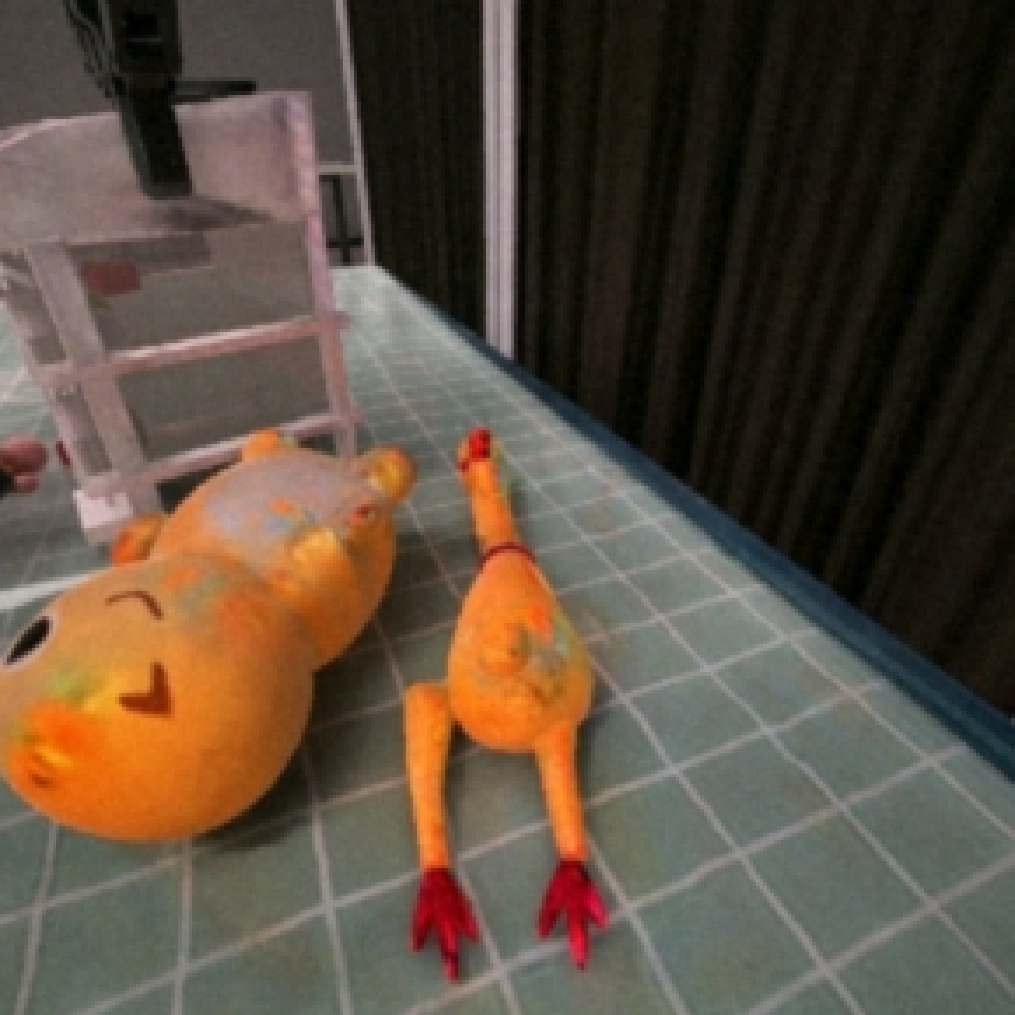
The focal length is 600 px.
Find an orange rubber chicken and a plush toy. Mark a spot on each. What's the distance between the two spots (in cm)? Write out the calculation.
Orange rubber chicken: at (491, 680), depth ≈ 23.5 cm
Plush toy: at (162, 698), depth ≈ 18.2 cm
Offset in the image plane ≈ 10.1 cm
Depth offset = 23.5 − 18.2 = 5.3 cm
Straight-line distance = √(offset in the image plane² + depth offset²) = √(10.1² + 5.3²) = 11.4 cm
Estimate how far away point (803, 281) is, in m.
0.62
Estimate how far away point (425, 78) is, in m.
1.11
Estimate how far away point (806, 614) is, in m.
0.33
